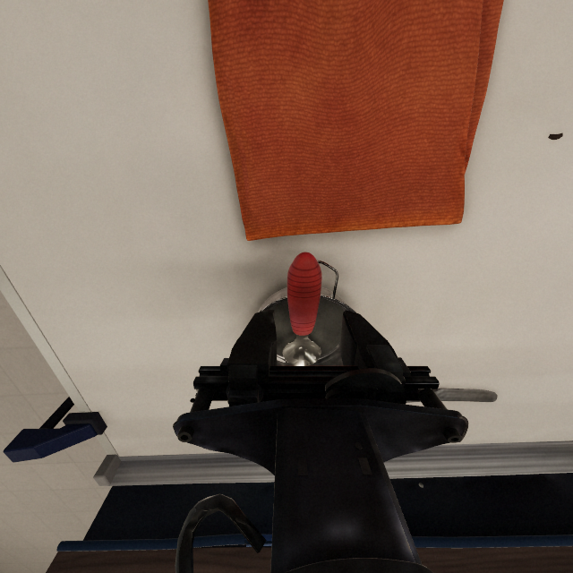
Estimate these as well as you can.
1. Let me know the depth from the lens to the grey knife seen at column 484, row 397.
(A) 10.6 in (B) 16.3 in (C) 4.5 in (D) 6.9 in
A
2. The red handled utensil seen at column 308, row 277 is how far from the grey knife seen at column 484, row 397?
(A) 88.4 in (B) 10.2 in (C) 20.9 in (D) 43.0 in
B
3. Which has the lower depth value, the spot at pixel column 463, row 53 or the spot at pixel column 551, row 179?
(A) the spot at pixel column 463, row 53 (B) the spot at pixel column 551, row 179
A
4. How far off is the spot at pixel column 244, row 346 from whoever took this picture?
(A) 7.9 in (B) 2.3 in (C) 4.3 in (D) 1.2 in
C
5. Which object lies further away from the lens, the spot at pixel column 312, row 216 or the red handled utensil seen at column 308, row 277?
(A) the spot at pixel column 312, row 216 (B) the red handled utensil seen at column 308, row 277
A
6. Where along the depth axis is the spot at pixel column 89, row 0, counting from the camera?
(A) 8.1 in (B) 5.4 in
B
